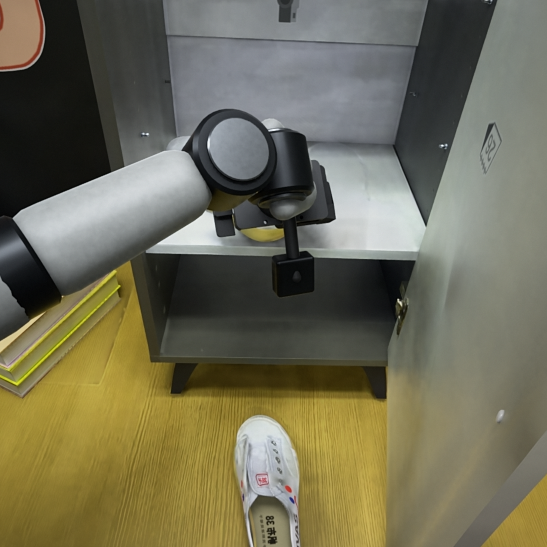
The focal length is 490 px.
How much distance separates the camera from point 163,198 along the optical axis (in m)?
0.320

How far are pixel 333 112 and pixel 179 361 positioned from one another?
0.464 meters

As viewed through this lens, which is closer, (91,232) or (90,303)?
(91,232)

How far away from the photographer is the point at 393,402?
0.630m

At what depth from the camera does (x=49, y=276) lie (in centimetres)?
28.9

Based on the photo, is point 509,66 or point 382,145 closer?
point 509,66

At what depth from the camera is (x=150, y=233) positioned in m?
0.323

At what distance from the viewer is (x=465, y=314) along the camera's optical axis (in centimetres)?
37.7

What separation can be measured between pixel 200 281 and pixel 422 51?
0.499 metres

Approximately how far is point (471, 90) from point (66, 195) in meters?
0.380

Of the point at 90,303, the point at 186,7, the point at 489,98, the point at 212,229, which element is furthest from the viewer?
the point at 90,303

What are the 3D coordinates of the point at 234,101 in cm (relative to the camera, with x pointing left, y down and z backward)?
(6.3, -27.6, -77.8)

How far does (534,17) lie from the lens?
32.6 cm

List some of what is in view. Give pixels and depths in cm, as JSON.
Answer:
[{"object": "white canvas shoe", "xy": [259, 491], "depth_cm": 63.1}]

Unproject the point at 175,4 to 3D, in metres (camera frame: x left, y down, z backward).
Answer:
(0.137, -0.375, -0.679)

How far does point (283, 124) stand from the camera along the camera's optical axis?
80.5cm

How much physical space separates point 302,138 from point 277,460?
1.538ft

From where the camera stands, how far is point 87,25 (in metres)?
0.418
